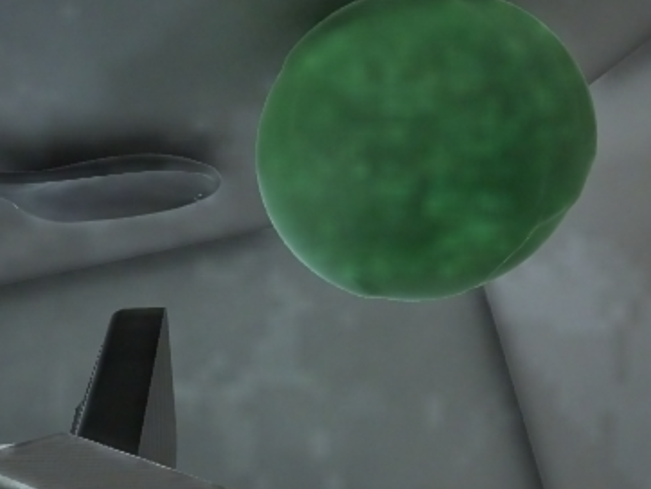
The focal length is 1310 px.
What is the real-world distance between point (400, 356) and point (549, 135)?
234 mm

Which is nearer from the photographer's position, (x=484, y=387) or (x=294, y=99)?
(x=294, y=99)

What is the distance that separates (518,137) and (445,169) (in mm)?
14

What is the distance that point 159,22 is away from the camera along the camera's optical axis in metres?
0.226

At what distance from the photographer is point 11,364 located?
16.38 inches

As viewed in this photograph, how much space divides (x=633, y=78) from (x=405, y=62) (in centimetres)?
14.1

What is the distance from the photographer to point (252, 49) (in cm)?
25.3

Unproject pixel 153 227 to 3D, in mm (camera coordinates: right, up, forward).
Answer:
(-51, 5, 394)

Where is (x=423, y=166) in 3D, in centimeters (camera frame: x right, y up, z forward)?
(1.6, 1.3, 21.6)

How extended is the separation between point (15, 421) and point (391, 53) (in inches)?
9.34

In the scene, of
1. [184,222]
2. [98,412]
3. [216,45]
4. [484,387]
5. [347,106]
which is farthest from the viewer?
[484,387]

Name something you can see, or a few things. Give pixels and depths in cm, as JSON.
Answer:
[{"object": "green ball", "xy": [414, 90], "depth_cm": 21.6}]

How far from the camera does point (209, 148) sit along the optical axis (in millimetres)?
319

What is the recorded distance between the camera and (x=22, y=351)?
1.370ft

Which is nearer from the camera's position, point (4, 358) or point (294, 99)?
point (294, 99)

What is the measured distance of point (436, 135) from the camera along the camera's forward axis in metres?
0.215

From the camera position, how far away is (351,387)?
44.2 cm

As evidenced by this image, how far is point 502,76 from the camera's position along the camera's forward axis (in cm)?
21.7
